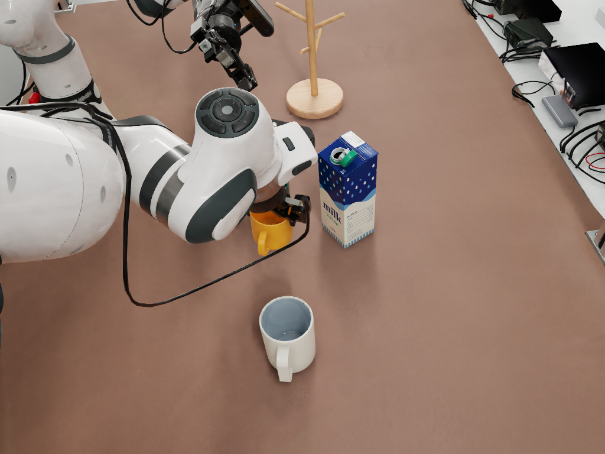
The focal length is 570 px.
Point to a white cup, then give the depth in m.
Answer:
[290,356], 0.852 m

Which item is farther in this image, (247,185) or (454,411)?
(454,411)

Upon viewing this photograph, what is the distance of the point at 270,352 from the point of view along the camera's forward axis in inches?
34.12

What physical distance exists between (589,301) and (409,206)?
1.180 ft

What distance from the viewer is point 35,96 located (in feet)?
3.908

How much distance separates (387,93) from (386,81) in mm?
48

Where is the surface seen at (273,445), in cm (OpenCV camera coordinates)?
(-4.2, 31.9, 82.6)

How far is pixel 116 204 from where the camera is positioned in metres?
0.448

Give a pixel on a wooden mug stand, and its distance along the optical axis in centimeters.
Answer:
(306, 101), 131.8 centimeters

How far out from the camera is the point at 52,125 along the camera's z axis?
0.409 metres

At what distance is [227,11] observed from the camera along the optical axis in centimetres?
107.6

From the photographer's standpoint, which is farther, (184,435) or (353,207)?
(353,207)

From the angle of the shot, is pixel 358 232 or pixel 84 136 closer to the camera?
pixel 84 136

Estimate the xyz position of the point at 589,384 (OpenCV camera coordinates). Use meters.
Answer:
(0.435, 0.238, 0.855)

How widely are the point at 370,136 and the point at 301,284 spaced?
42.0 cm

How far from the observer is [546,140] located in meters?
1.210

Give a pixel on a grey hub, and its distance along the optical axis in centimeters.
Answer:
(560, 114), 124.9 centimeters

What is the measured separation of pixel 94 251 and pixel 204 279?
0.773ft

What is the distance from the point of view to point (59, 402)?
892 millimetres

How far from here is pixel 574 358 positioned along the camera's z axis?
884 mm
